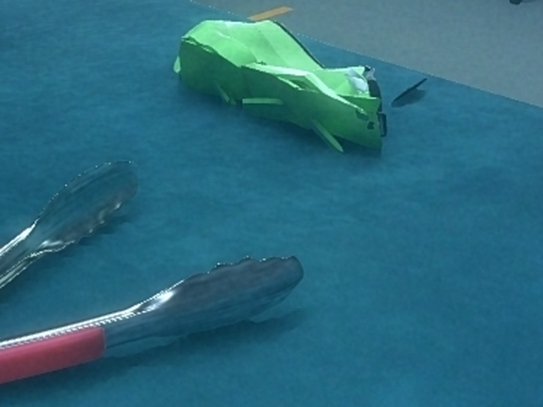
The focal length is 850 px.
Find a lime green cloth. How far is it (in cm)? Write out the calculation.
Pixel: (238, 51)
Edge pixels: (184, 36), (386, 119)
Apparent size = √((386 − 184)² + (119 − 36)²) = 218 px
Actual size ≈ 16.2 cm
Depth = focal length × actual size ÷ apparent size = 850 × 16.2 ÷ 218 = 63.2 cm
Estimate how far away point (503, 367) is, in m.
0.387
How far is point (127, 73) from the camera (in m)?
0.678
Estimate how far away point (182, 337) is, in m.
0.399
